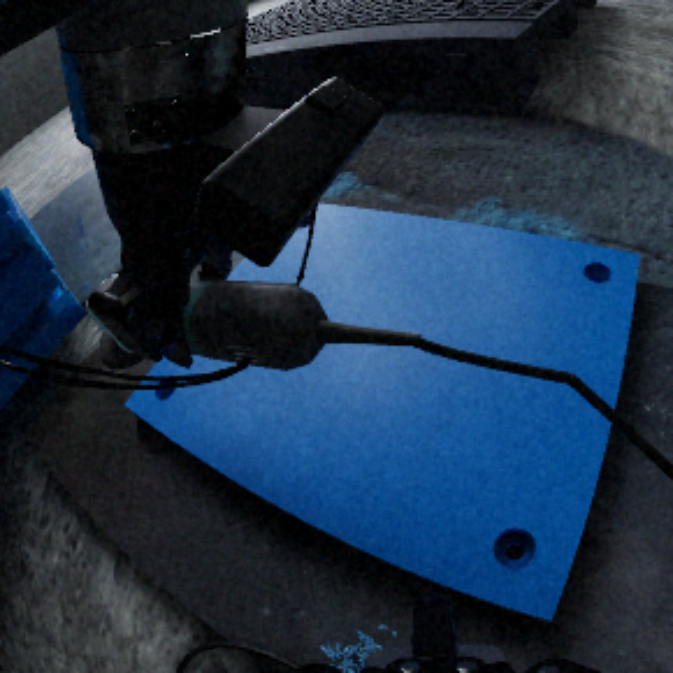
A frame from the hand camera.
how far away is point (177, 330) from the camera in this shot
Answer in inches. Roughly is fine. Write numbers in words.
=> eleven inches
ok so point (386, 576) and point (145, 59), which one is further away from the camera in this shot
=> point (386, 576)
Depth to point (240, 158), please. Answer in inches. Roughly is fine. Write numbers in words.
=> six inches
